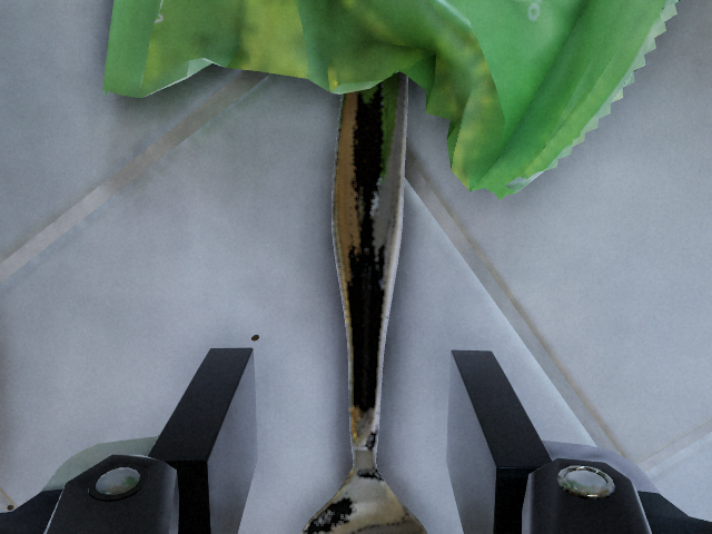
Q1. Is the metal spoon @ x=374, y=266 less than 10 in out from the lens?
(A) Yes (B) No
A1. (A)

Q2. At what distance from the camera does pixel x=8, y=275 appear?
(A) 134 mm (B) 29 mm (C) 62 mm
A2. (A)

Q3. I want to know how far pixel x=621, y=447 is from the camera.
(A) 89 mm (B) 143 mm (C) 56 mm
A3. (B)

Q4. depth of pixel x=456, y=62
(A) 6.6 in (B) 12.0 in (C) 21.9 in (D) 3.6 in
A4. (D)

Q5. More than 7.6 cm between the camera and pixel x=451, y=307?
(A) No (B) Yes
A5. (B)

